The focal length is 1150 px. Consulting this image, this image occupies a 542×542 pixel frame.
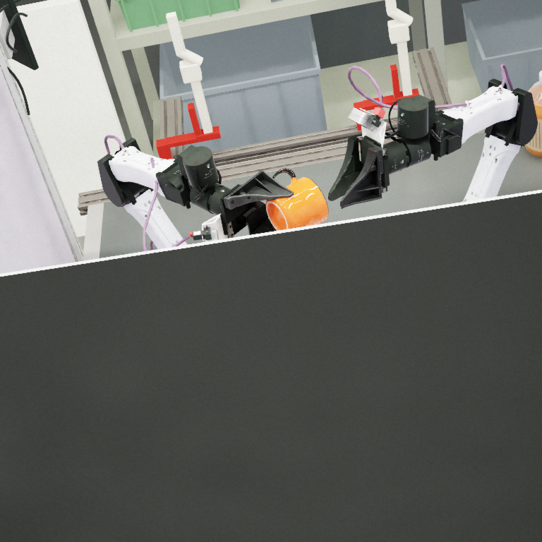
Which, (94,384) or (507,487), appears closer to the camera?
(94,384)

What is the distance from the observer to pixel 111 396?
1.562 meters

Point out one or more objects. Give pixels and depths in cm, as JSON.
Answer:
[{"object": "orange cup", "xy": [300, 212], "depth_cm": 209.7}]

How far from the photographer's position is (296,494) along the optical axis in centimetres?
173.4

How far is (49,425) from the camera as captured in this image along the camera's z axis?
1598 millimetres

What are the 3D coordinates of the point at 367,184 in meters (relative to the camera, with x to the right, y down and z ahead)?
(0.178, -0.160, 2.134)

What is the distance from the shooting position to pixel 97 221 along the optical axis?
2924mm

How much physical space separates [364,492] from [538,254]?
51.7cm

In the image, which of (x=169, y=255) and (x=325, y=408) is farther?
(x=325, y=408)

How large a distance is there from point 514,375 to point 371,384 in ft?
0.639

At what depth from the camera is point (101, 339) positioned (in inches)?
58.38

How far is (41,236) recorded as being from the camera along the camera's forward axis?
2.546 metres

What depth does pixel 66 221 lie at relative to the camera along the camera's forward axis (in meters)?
2.731

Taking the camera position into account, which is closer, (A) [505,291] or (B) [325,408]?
(A) [505,291]

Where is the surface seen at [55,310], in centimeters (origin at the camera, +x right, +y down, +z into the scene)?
(-26.9, 4.9, 144.3)

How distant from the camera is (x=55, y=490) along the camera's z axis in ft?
5.588

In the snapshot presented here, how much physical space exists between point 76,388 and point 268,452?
0.299 meters

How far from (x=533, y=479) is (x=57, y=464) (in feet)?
2.323
